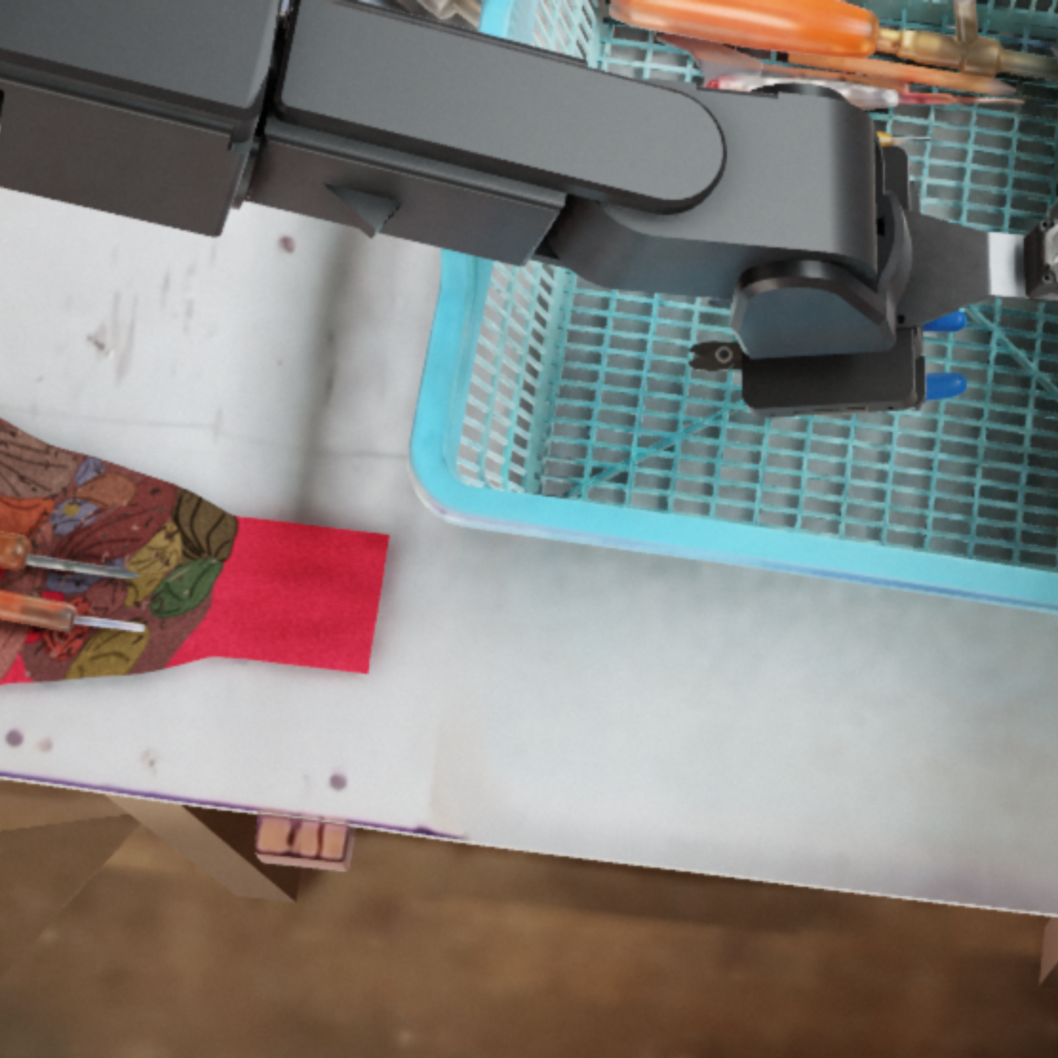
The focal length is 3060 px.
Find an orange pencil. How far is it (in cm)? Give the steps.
Position in the image: (963, 84)
Opposite edges: (787, 54), (1016, 90)
Size in pixels = √((1016 − 787)² + (90 − 54)²) = 232 px
Physical size ≈ 10.1 cm
Depth = focal length × physical size ÷ size in pixels = 3060 × 10.1 ÷ 232 = 133.2 cm
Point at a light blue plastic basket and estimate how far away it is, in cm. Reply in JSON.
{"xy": [587, 522], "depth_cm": 118.2}
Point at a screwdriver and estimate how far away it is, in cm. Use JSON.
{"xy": [52, 619], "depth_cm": 126.0}
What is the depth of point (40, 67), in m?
0.939
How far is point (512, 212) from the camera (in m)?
1.025
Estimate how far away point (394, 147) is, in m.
1.002
